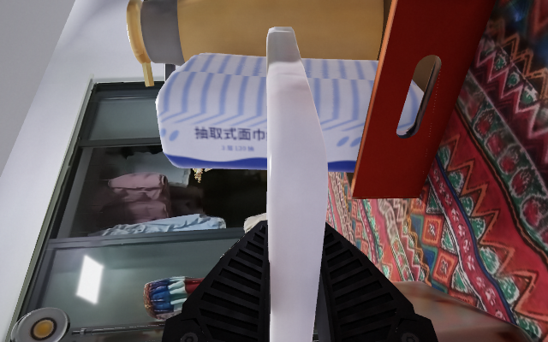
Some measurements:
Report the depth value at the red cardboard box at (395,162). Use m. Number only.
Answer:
0.304
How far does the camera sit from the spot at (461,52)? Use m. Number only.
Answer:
0.242
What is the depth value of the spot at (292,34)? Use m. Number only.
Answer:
0.198
